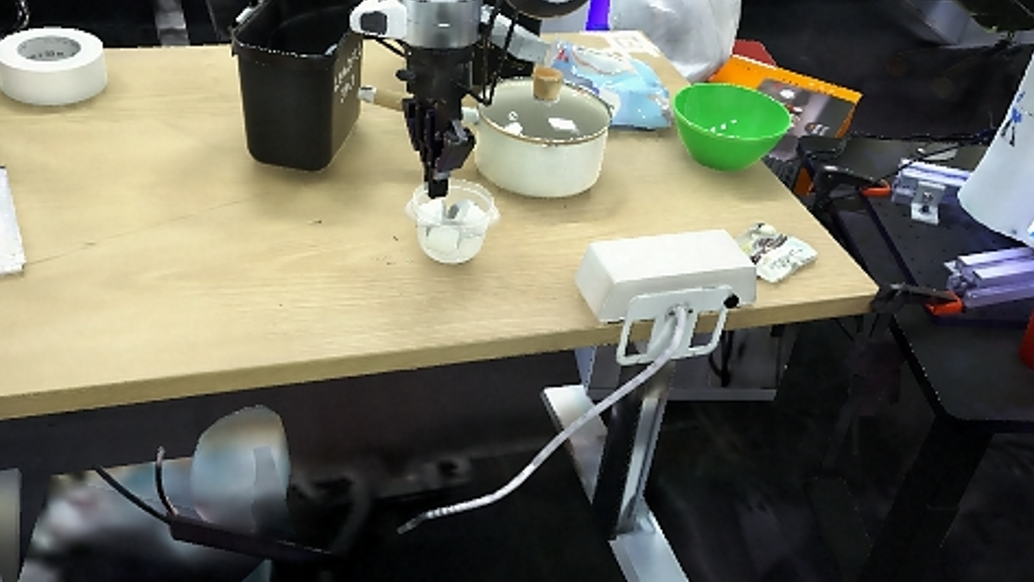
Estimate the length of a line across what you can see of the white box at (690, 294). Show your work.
Physical span ≈ 18.9 cm
Edge pixels: (588, 305), (755, 288)
Apparent span = √((755 − 588)² + (305 − 288)²) = 168 px
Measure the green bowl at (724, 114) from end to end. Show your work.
Physical span ≈ 15.3 cm
Edge pixels: (677, 126), (789, 126)
Apparent span = 789 − 677 = 112 px
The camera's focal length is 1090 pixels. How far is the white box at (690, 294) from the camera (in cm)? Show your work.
Distance from the camera = focal length × physical span / apparent span = 1090 × 18.9 / 168 = 122.6 cm
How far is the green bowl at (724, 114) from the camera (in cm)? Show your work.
Distance from the camera = focal length × physical span / apparent span = 1090 × 15.3 / 112 = 148.9 cm
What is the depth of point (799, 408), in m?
2.229
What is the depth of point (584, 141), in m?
1.307
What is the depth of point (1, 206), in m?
1.213
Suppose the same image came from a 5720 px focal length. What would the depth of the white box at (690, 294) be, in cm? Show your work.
Distance from the camera = focal length × physical span / apparent span = 5720 × 18.9 / 168 = 643.5 cm
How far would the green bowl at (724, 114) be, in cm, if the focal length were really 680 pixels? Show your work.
Distance from the camera = focal length × physical span / apparent span = 680 × 15.3 / 112 = 92.9 cm
